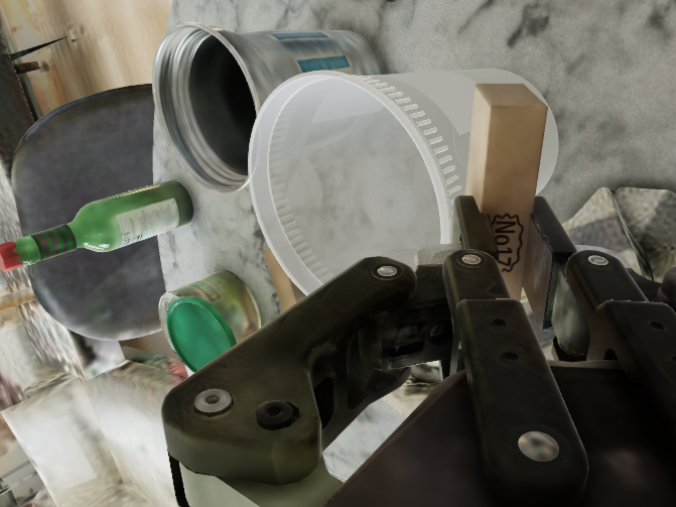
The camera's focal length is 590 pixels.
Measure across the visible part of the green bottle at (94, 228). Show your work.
Physical size ~ 16.2 cm
Endpoints: (15, 252), (191, 199)
Size in the image = sqrt((191 - 15)**2 + (252 - 199)**2) = 184 px
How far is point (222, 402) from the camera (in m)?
0.09
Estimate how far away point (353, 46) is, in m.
0.37
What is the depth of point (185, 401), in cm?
8.6
